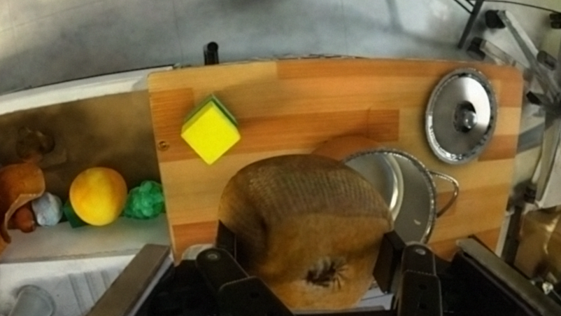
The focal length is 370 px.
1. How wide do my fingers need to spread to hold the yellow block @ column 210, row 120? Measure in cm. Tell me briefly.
3.1 cm, roughly.
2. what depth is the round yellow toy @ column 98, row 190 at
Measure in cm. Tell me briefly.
Depth: 35.4 cm.
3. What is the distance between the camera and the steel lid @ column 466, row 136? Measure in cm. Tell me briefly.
Its depth is about 32.6 cm.
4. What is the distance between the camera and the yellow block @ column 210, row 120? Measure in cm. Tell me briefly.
I'd say 24.3 cm.
